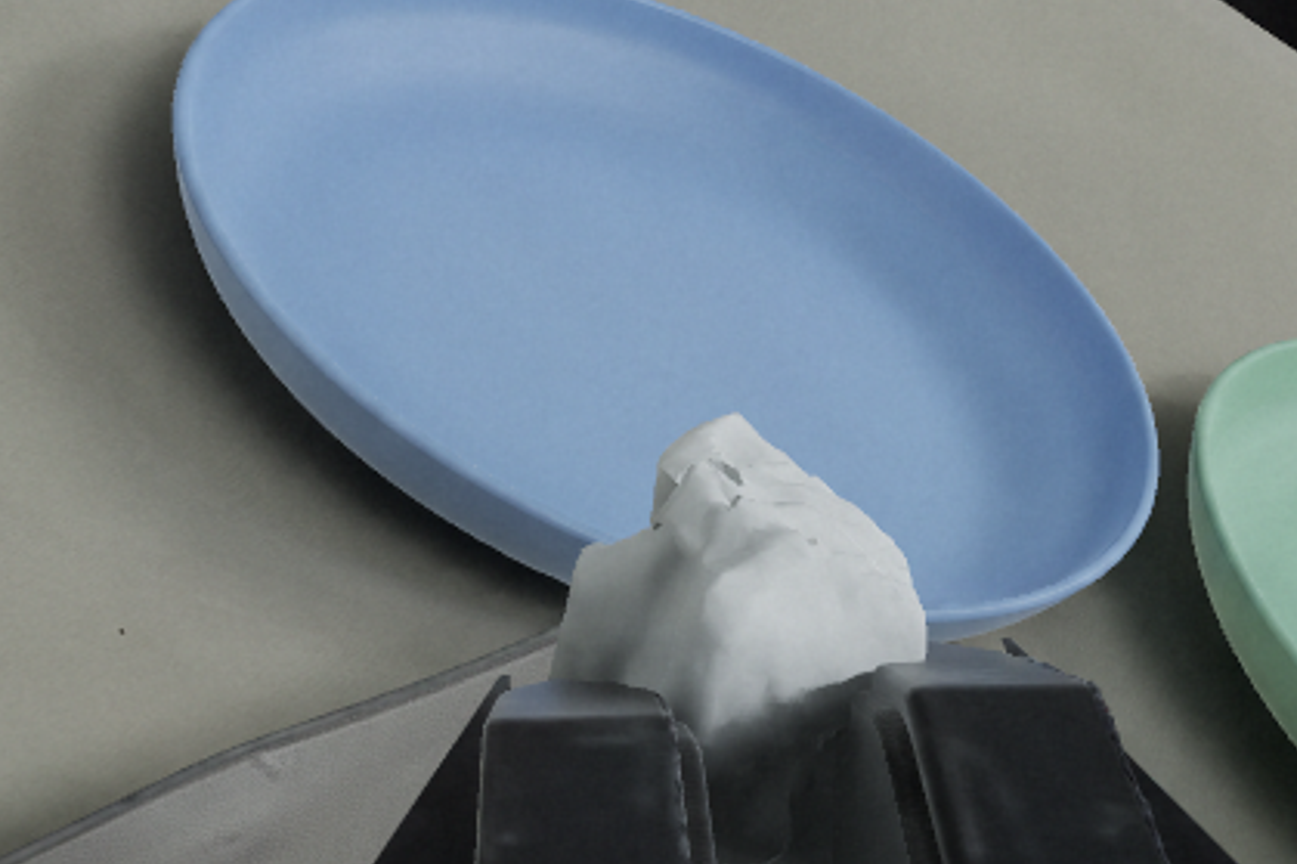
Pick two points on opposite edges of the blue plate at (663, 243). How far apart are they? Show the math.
True size ~ 18.9 cm
Edges: (179, 72), (1129, 547)
Size in pixels = sqrt((1129 - 179)**2 + (547 - 72)**2) = 1062 px
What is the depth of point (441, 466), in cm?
34.2
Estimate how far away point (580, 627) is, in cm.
9.4
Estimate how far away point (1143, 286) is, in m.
0.542
